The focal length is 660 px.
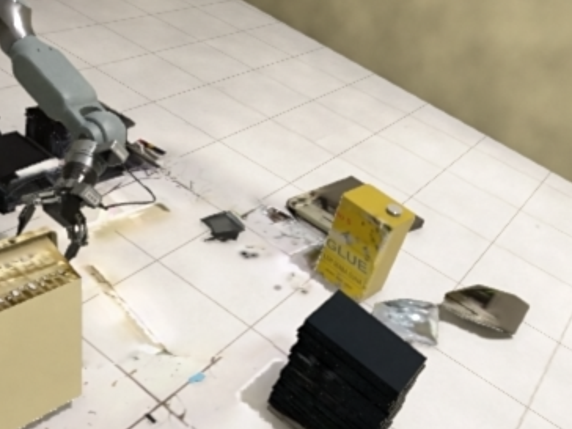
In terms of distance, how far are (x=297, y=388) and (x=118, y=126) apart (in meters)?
0.627

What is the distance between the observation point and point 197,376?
4.541 feet

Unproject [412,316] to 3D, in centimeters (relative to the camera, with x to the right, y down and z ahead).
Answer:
(32.2, 25.9, 168.0)

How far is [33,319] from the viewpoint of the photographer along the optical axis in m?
1.074

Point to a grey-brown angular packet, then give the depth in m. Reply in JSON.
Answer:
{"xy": [484, 313], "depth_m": 1.703}

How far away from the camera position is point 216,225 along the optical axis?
180.9 centimetres

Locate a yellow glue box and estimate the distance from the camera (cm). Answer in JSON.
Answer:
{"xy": [362, 222], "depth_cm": 160.9}

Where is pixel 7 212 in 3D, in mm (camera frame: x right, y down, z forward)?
(-695, -4, 1650)

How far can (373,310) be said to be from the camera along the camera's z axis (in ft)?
5.516

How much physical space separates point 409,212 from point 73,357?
86.0cm

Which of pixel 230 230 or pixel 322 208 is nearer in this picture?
pixel 230 230

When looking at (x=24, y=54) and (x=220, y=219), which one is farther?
(x=220, y=219)

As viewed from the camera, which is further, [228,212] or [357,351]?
[228,212]

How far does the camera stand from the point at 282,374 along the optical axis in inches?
52.10

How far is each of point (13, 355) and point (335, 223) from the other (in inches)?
33.33

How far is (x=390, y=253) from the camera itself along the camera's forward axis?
5.430ft

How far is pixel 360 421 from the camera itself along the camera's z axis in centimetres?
122.7

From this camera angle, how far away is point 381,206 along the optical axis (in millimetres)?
1623

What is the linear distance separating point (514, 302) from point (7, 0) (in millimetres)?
1418
